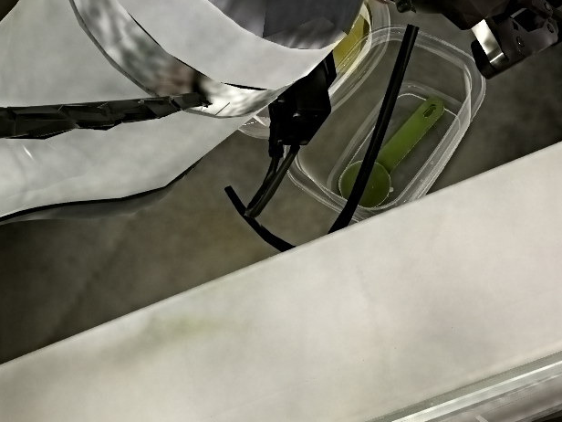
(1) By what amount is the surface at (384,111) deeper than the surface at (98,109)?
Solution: around 6.4 inches
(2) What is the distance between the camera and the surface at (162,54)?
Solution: around 8.6 inches
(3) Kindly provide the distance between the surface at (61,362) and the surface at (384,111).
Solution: around 7.8 inches
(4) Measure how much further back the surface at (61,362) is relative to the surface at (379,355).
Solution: around 1.9 inches
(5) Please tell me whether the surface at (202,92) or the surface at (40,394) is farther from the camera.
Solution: the surface at (40,394)
